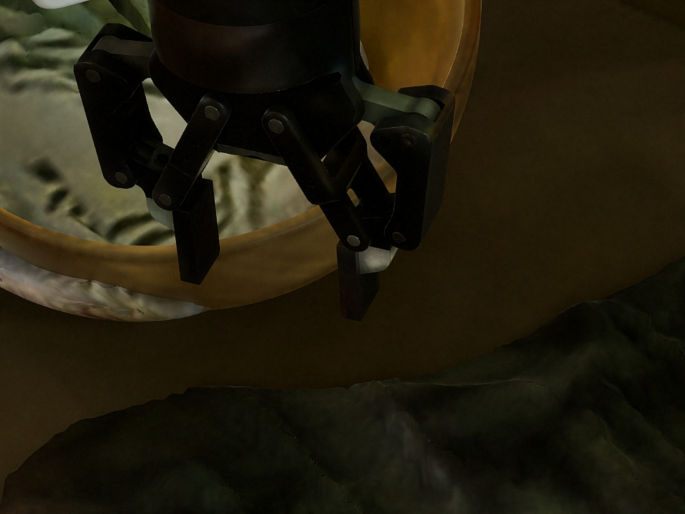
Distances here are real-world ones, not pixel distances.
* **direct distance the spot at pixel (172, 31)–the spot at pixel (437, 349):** 0.41 m
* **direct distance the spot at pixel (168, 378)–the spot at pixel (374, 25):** 0.21 m
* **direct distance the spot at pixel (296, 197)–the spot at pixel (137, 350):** 0.12 m
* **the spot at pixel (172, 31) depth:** 0.89 m
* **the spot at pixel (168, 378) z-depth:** 1.25 m
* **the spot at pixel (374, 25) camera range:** 1.31 m
